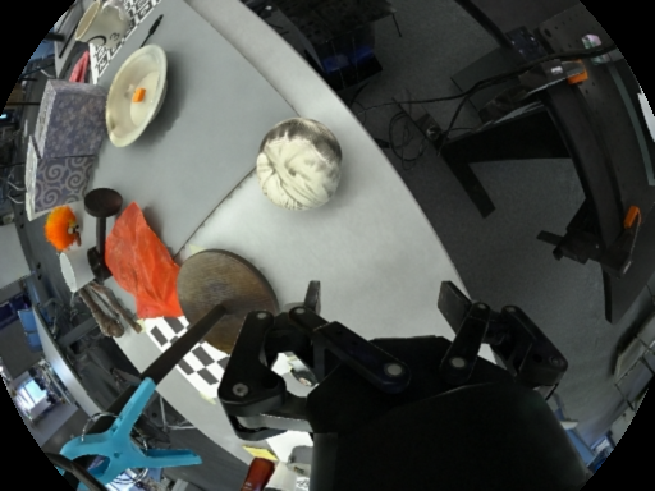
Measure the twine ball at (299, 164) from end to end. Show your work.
Real size ≈ 7.6 cm
Edges: (257, 164), (342, 164)
Size in the image = 342 − 257 = 85 px
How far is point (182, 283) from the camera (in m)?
0.308
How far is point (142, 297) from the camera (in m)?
0.311
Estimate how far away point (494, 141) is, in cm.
43.2
